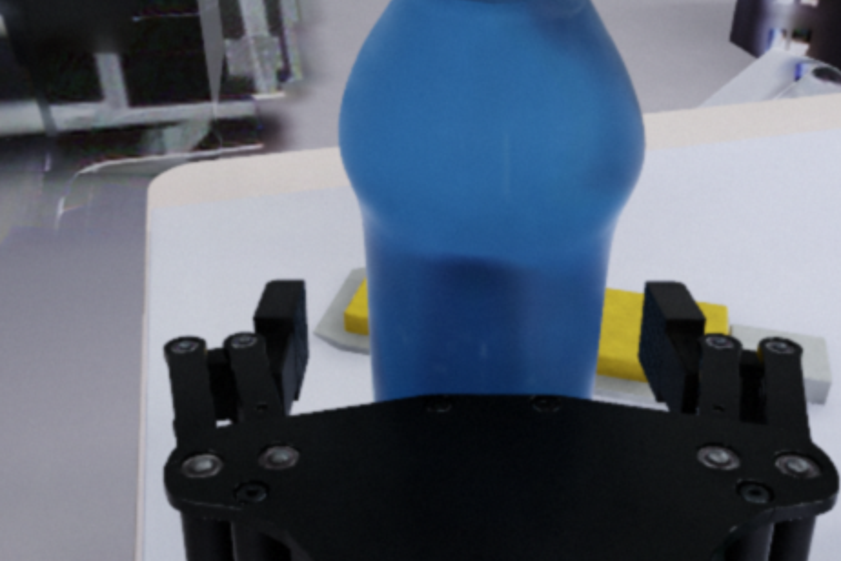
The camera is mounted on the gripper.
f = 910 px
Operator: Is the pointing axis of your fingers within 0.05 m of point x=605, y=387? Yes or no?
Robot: No
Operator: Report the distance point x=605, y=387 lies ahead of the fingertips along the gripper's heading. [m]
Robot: 0.106
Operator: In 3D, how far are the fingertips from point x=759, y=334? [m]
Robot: 0.180
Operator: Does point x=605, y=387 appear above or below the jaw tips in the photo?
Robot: Below
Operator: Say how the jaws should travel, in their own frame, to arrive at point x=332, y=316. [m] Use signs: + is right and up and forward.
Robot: (-0.046, -0.070, 0.148)
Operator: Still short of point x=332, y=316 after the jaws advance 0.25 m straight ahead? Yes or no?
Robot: No
